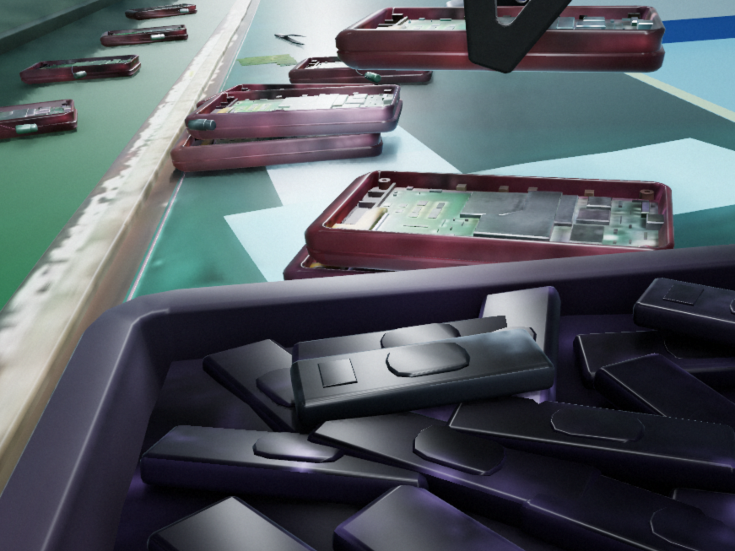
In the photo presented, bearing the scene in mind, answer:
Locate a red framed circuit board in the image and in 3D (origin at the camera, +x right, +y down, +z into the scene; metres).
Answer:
(95, 69), at (-0.268, -0.203, 0.799)

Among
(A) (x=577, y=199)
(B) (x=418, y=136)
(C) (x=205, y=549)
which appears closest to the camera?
(C) (x=205, y=549)

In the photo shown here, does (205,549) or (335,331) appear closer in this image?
(205,549)

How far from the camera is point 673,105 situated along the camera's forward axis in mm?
493

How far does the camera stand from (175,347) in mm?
185

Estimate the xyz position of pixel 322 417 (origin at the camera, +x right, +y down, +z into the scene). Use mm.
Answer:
(-8, 24, 137)

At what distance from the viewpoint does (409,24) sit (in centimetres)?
30.5

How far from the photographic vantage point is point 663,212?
0.796 ft

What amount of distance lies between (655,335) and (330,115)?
266 millimetres

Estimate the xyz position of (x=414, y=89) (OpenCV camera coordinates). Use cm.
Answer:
(3.5, -13.7, 59.0)

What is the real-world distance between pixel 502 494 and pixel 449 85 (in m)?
0.506

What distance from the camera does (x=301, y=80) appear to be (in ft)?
2.013

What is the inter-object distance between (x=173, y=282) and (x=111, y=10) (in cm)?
141.8

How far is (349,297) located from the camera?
183mm

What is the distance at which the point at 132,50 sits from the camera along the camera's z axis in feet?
3.281

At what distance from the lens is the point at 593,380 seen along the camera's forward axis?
0.151 metres

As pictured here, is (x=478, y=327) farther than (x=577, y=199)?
No

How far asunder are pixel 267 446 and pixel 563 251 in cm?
12.1
